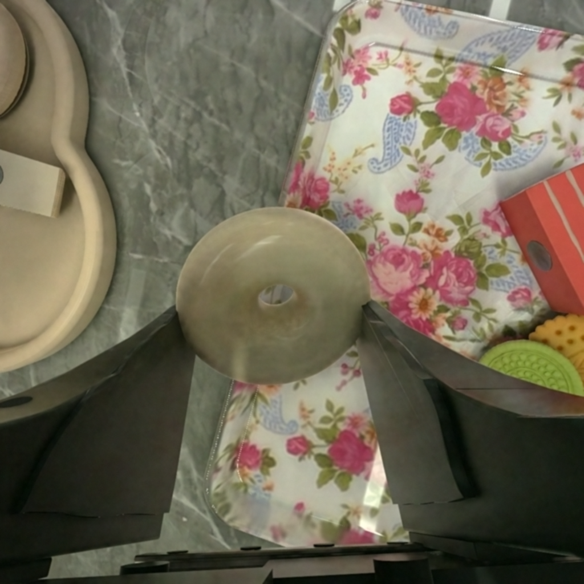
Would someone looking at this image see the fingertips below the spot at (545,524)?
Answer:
No.
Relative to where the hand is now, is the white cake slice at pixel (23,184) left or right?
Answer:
Left, no doubt.
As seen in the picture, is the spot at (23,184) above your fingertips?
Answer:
Yes.
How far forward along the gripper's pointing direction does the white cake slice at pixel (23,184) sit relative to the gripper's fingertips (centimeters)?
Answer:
Close to 7.9 cm.
